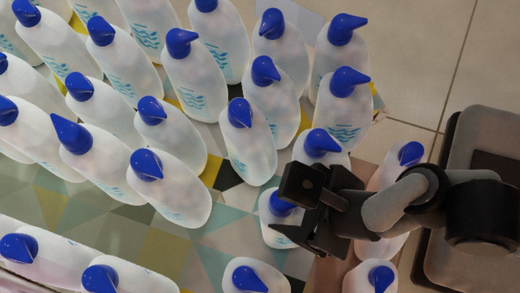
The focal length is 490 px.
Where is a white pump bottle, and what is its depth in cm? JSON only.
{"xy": [182, 55], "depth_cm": 73.2}
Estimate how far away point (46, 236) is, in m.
0.611
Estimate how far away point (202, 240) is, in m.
0.866
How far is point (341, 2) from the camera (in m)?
1.577
